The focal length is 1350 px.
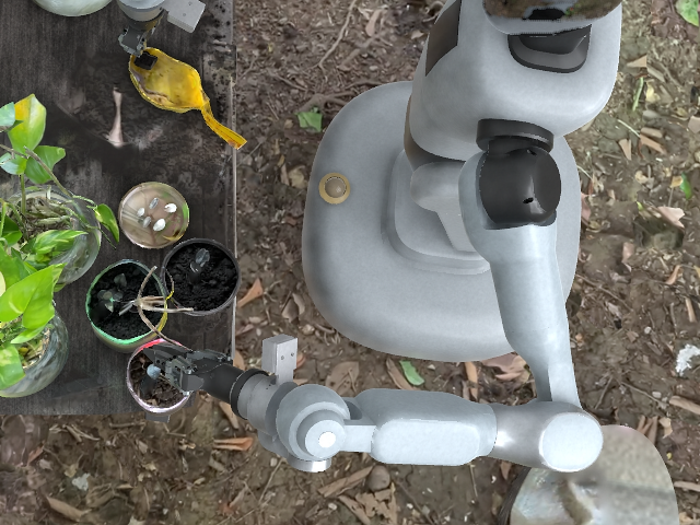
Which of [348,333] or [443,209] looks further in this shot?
[348,333]

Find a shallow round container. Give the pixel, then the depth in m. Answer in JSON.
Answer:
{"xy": [164, 196], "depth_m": 2.197}

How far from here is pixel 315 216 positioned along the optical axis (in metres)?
2.69

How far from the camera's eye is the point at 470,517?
9.386ft

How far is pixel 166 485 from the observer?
279.2 centimetres

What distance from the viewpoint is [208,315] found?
217.1 centimetres

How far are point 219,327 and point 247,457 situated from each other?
725mm

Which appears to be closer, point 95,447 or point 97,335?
point 97,335

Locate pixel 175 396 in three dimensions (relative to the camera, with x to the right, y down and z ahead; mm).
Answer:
(-265, 203, 2045)

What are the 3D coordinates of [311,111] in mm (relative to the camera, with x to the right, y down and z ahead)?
(-86, -334, 2967)

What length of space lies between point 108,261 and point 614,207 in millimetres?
1340

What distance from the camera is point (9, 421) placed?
9.073ft

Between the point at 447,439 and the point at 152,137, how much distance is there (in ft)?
2.58

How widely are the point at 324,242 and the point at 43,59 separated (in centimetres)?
70.1

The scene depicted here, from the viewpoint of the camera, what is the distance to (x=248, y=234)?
2.92 meters

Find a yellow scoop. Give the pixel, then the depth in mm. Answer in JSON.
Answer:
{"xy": [160, 82], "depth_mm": 2236}

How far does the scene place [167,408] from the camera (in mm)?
2021

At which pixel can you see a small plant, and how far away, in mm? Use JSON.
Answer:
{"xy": [107, 298], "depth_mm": 1951}

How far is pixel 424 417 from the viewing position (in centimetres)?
172.8

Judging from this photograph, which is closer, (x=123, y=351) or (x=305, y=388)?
(x=305, y=388)
